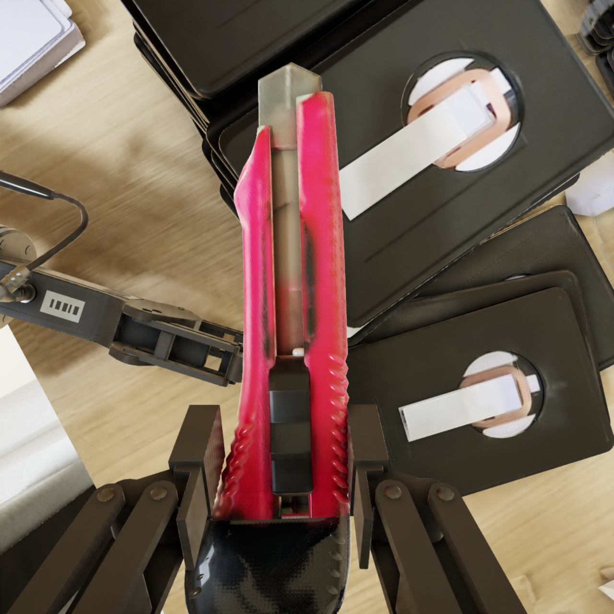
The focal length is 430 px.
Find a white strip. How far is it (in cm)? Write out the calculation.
Location: (476, 398)
Opposite edges: (403, 424), (516, 390)
Apparent span = sqrt((516 - 403)**2 + (424 - 390)**2) = 118 px
Actual span ~ 6.9 cm
Distance from the camera = focal length * actual span / apparent span = 430 * 6.9 / 118 = 25.1 cm
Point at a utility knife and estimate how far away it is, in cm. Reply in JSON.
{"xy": [286, 434], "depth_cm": 10.6}
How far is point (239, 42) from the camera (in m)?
0.185
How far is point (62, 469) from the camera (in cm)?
69.8
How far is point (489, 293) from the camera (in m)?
0.262
